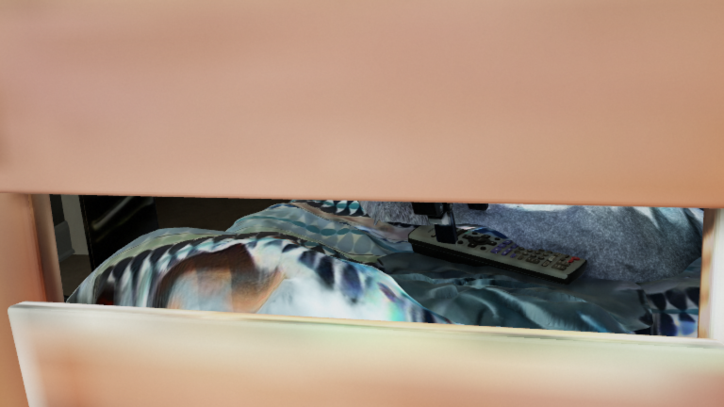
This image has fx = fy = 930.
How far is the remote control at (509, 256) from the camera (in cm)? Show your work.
True span: about 19.4 cm
Endpoints: (408, 234), (582, 273)
Span in the image = sqrt((582 - 408)^2 + (273 - 234)^2) = 178 px
Depth = focal length * true span / span in the image = 930 * 19.4 / 178 = 101.4 cm
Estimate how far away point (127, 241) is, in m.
1.387
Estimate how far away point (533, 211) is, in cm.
97.7
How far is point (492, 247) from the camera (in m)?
0.982
